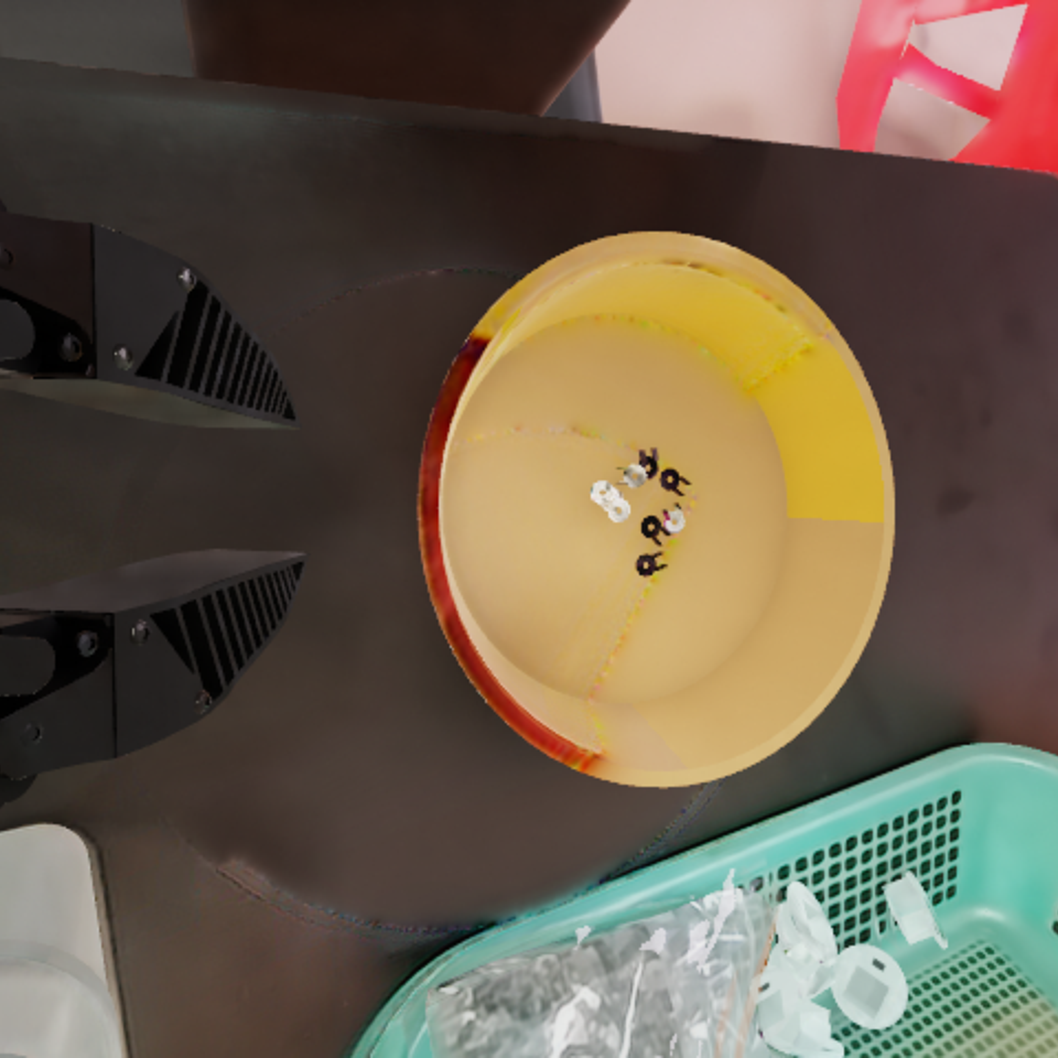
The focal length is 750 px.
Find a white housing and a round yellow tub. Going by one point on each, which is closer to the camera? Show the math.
White housing: pixel (860, 984), depth ≈ 38.7 cm
Round yellow tub: pixel (508, 609), depth ≈ 30.2 cm
Compare the depths: 30.2 < 38.7
Answer: round yellow tub
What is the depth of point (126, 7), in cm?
49.6
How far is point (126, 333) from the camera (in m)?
0.114
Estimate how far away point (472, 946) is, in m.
0.297
